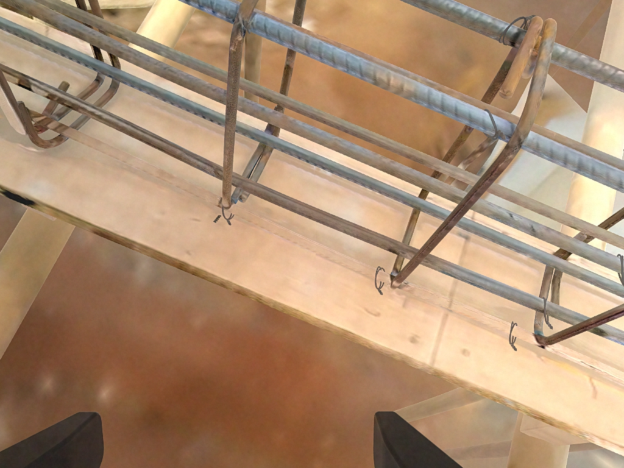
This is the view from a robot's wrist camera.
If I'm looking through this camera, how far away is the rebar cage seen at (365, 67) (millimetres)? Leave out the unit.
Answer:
314
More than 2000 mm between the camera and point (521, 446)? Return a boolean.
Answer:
false
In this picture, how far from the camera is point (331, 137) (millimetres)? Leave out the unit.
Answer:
376
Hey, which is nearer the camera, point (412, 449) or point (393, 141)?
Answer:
point (412, 449)
